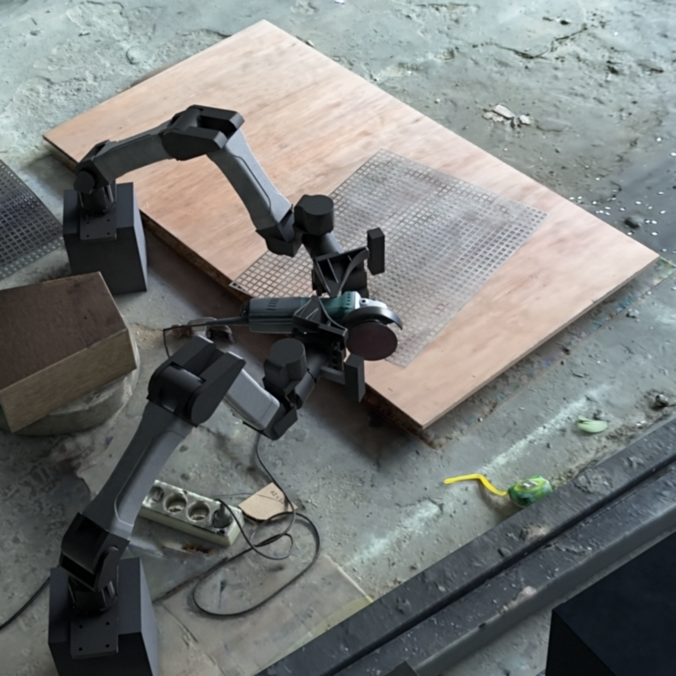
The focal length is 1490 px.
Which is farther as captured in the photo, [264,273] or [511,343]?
[264,273]

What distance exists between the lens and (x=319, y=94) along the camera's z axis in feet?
11.153

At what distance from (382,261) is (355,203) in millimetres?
415

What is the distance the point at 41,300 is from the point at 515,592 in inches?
41.51

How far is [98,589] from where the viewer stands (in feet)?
7.202

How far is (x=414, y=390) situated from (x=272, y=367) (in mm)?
395

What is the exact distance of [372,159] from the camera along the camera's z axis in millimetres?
3213

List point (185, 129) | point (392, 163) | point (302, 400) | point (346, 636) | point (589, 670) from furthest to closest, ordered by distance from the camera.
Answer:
point (392, 163) > point (185, 129) > point (302, 400) > point (346, 636) > point (589, 670)

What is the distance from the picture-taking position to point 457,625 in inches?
91.55

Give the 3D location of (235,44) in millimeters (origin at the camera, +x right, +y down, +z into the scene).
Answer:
(-244, -701, 3568)

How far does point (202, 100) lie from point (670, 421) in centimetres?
139.9

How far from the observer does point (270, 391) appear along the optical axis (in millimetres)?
2460

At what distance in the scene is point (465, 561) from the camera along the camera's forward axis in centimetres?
239.5

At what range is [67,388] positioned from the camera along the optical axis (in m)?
2.736

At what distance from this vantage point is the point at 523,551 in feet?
7.924

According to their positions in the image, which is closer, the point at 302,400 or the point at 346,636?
the point at 346,636

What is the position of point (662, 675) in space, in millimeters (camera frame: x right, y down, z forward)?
(306, 318, 1407)
